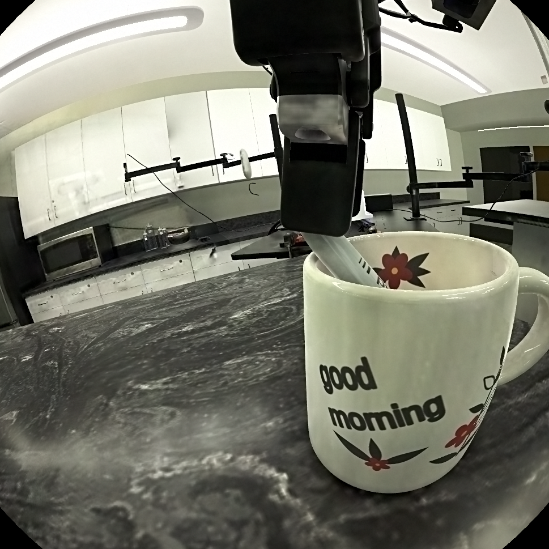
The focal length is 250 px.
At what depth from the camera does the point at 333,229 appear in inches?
2.74

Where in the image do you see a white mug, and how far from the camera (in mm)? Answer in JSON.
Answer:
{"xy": [381, 373], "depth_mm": 61}

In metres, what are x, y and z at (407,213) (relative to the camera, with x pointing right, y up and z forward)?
(0.620, 0.284, 1.023)

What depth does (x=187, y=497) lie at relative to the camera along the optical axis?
8.8 cm

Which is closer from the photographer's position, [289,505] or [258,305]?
[289,505]

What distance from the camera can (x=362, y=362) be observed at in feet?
0.213

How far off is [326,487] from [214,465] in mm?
63

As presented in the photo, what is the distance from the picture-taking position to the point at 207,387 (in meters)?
0.179

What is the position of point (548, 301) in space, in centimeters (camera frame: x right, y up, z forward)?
(12.7, -1.3, 6.3)

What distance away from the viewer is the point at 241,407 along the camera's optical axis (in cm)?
15.5

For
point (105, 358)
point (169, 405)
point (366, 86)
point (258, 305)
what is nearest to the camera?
point (366, 86)

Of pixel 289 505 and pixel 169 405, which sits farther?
pixel 169 405

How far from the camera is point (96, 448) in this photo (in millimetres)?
111

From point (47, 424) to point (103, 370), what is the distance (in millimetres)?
89

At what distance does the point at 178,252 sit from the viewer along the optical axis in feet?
5.773

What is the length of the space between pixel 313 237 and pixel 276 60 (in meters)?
0.066

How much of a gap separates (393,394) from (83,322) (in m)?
0.460

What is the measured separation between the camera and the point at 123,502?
0.252 ft
